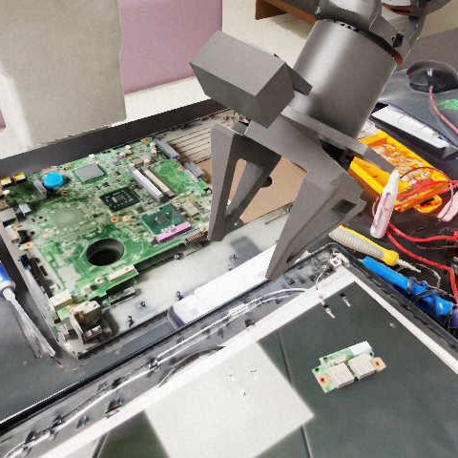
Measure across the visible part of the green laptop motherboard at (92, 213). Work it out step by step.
Real size ~ 19.5 cm
Edges: (29, 251), (179, 163)
Apparent size = sqrt((179 - 29)**2 + (251 - 163)**2) = 174 px
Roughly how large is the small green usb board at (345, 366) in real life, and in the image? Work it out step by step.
Real size ~ 4.8 cm
Edges: (315, 378), (373, 356)
Apparent size = sqrt((373 - 315)**2 + (378 - 356)**2) = 62 px
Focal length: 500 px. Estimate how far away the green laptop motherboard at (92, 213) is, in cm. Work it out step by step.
Depth = focal length * real size / apparent size = 500 * 19.5 / 174 = 56.0 cm
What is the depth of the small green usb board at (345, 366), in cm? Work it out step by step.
Depth = focal length * real size / apparent size = 500 * 4.8 / 62 = 38.7 cm
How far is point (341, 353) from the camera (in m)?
0.37
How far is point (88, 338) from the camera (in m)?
0.41
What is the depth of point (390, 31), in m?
0.28
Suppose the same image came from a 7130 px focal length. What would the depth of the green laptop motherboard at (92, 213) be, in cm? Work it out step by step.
Depth = focal length * real size / apparent size = 7130 * 19.5 / 174 = 799.1 cm
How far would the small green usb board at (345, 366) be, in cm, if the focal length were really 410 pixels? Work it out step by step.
Depth = focal length * real size / apparent size = 410 * 4.8 / 62 = 31.7 cm
